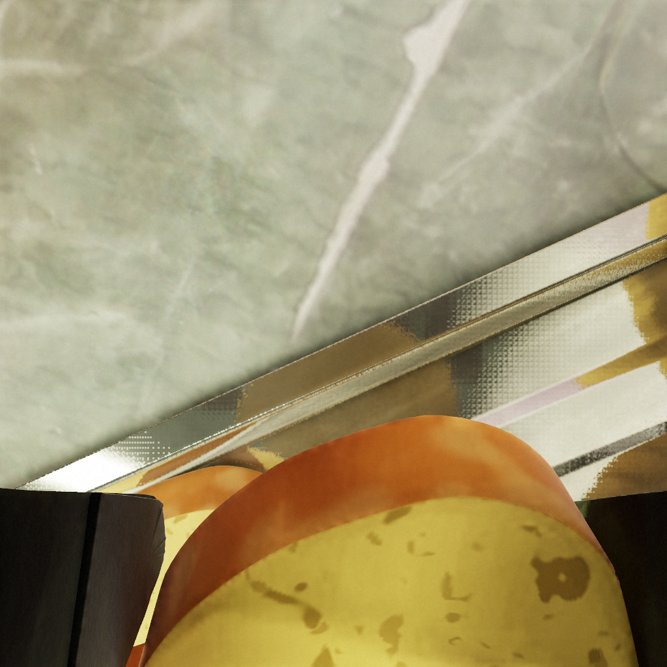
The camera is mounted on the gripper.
The real-world distance between the spot at pixel (438, 266) and the spot at pixel (348, 327) is approximately 31 millimeters.
The spot at pixel (191, 514) appears at a camera distance of 161 millimeters.
The camera is separated from the spot at pixel (501, 155) by 164 millimeters.
Looking through the camera, the spot at pixel (615, 356) is about 172 millimeters away.
Compared with the spot at pixel (10, 587), the spot at pixel (438, 266) is farther from the lens by 107 millimeters.
